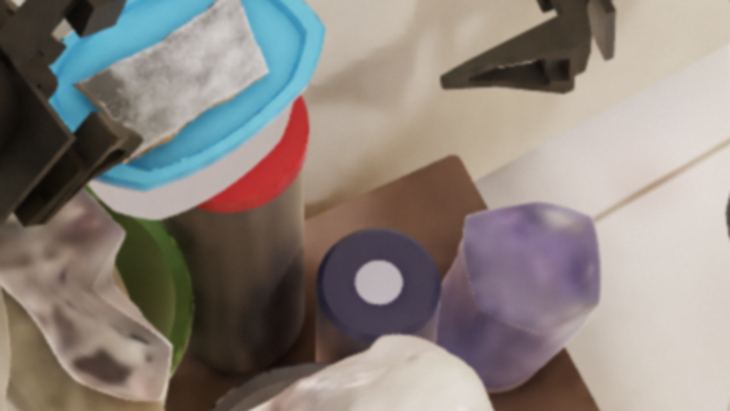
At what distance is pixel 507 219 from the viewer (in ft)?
6.62

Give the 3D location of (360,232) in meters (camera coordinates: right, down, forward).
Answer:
(-0.003, 0.016, 1.906)

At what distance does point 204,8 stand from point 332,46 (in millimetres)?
254

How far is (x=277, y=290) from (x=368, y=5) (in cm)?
18.4

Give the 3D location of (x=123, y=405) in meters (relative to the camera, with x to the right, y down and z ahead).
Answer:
(-0.129, 0.107, 1.719)

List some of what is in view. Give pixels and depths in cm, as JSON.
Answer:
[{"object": "grey rectangular sheet", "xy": [174, 73], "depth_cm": 174.1}]

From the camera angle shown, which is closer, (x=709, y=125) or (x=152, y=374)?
(x=152, y=374)

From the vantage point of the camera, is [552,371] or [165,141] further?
[552,371]

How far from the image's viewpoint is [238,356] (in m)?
2.05

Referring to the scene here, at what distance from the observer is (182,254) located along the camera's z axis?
6.160ft

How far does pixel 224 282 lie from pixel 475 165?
0.42 metres

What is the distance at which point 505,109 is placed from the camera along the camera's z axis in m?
2.26

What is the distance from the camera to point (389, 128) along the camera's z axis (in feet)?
7.12

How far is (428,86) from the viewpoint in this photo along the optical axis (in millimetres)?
2146

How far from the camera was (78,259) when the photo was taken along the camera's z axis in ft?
5.60

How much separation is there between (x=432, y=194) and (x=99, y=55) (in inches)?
17.17

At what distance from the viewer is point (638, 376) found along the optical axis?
2289mm
